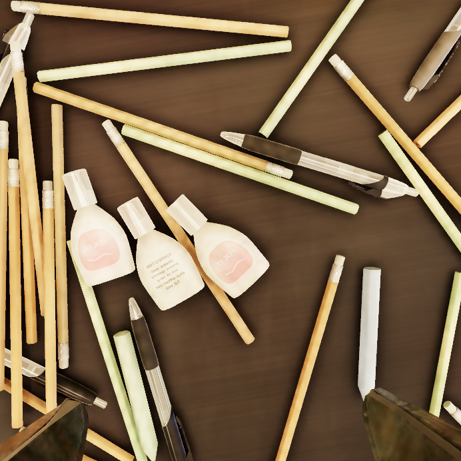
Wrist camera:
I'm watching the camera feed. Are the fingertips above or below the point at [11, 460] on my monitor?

The fingertips appear above the point at [11, 460] in the frame.

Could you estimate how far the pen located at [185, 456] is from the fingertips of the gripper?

The straight-line distance between the gripper tips and the pen located at [185, 456] is 9.0 inches.

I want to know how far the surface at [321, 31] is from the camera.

Looking through the camera, the surface at [321, 31] is about 12.1 inches away.

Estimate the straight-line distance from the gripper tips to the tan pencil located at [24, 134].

Distance from the fingertips to the tan pencil located at [24, 134]: 9.2 inches.

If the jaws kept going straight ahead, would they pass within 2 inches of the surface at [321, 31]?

no

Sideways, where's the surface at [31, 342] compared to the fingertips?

For the fingers to line up with the surface at [31, 342], the hand should shift 5.1 inches left.

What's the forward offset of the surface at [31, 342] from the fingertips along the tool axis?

Measured along the approach axis, the fingertips are short of the surface at [31, 342] by 5.3 inches.

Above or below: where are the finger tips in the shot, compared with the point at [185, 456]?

In the shot, the finger tips are above the point at [185, 456].

